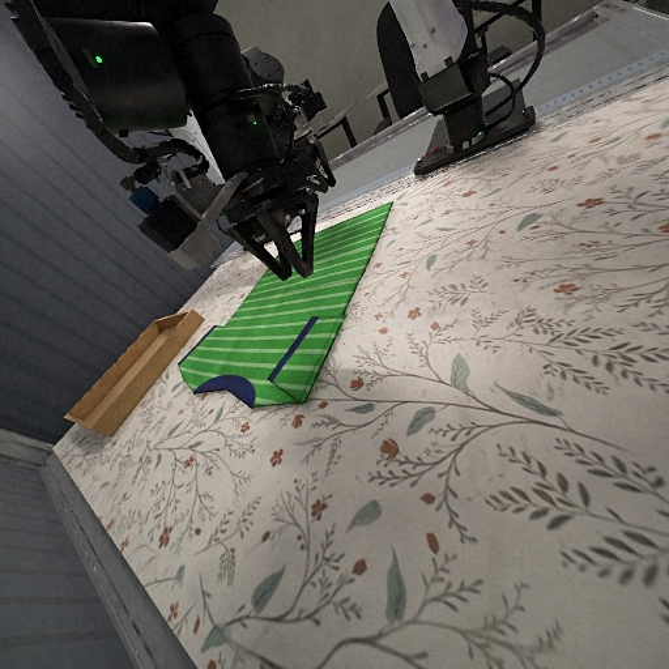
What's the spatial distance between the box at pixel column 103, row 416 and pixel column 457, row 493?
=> Best guess: 59.9 cm.
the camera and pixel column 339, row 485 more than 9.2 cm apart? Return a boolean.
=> true
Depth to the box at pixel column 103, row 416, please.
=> Close to 47.7 cm.
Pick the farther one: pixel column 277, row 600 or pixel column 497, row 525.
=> Pixel column 277, row 600 is further.
